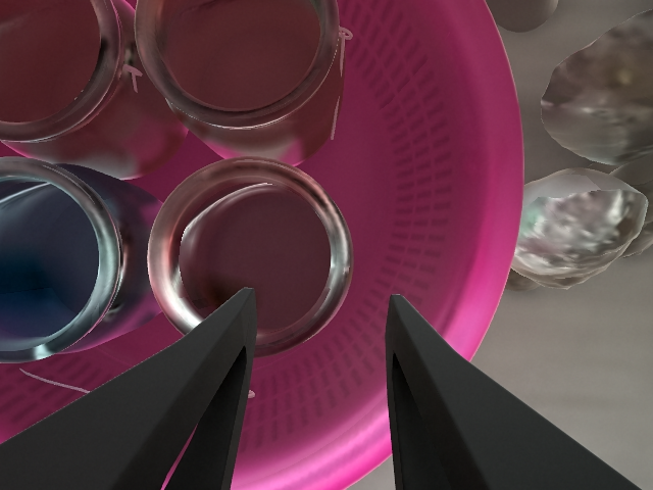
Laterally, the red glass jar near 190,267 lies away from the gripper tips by 67 millimetres left.
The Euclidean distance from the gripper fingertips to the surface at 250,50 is 196 millimetres.
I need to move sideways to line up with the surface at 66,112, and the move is 99 millimetres left.
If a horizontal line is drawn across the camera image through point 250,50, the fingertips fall below it.
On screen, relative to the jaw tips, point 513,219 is higher.
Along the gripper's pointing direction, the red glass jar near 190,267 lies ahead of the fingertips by 87 millimetres.
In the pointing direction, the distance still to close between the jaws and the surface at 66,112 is 78 millimetres.
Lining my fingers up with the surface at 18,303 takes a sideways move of 151 millimetres left.
